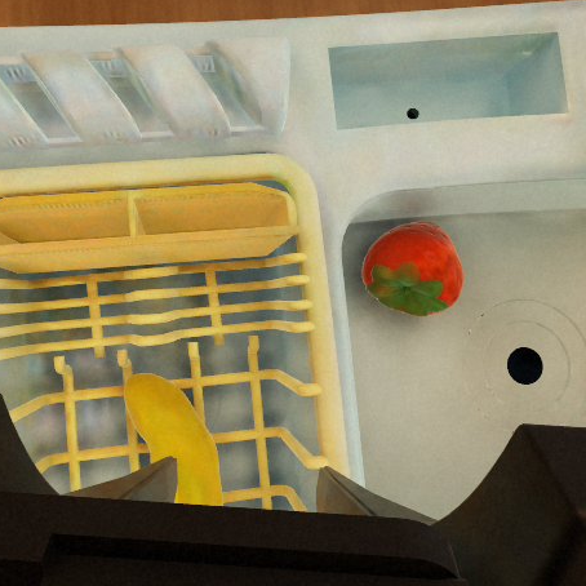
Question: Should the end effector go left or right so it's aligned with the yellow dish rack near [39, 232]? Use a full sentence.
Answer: The yellow dish rack near [39, 232] is positioned to the gripper's left.

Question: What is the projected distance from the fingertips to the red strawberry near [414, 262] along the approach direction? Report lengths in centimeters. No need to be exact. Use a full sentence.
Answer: The forward distance from the fingertips along the gripper's axis to the red strawberry near [414, 262] is 9 cm.

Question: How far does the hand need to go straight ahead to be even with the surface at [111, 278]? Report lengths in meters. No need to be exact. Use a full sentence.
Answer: The fingertips would come level with the surface at [111, 278] after a forward move of 0.08 m.

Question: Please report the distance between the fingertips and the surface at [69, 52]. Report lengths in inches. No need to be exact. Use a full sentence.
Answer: The surface at [69, 52] is located 6 in from the end effector's fingertips.

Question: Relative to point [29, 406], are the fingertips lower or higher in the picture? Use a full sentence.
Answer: The fingertips are lower in the picture.

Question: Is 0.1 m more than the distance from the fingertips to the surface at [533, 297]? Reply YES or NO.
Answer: NO

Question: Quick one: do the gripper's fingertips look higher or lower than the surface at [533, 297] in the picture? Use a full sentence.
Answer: The gripper's fingertips are lower in the picture.

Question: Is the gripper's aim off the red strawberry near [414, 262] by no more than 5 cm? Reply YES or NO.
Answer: NO

